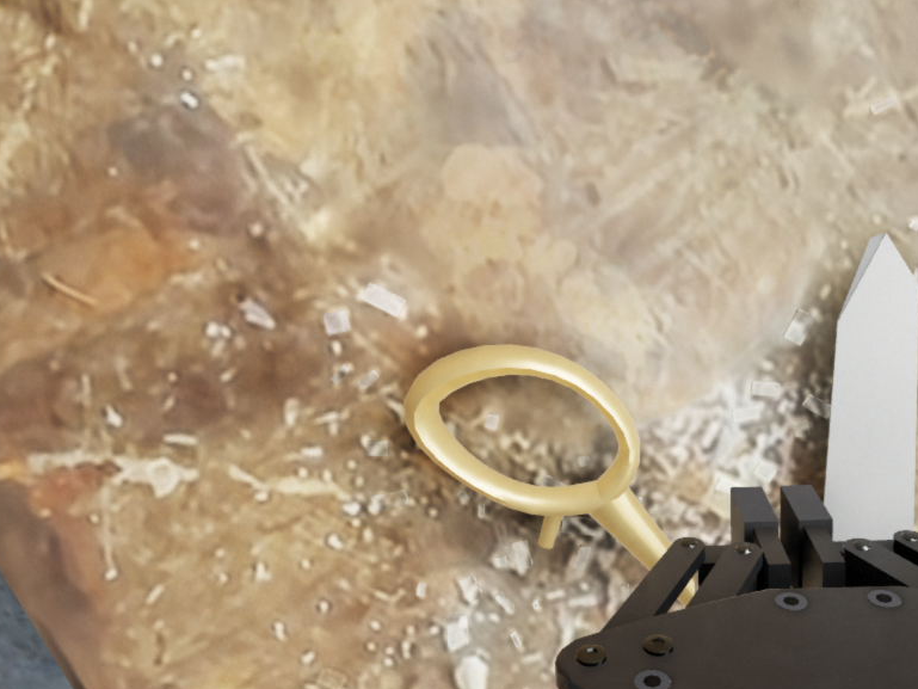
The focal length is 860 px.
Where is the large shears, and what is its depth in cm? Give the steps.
Pixel: (880, 403)
Edge pixels: (832, 385), (916, 387)
Size in the image = sqrt((916 - 832)^2 + (387 - 385)^2) = 84 px
Physical size: about 1.9 cm
Distance from the camera = focal length * physical size / size in the image = 860 * 1.9 / 84 = 19.5 cm
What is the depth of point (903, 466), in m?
0.201
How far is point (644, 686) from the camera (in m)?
0.119
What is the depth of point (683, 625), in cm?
13.4
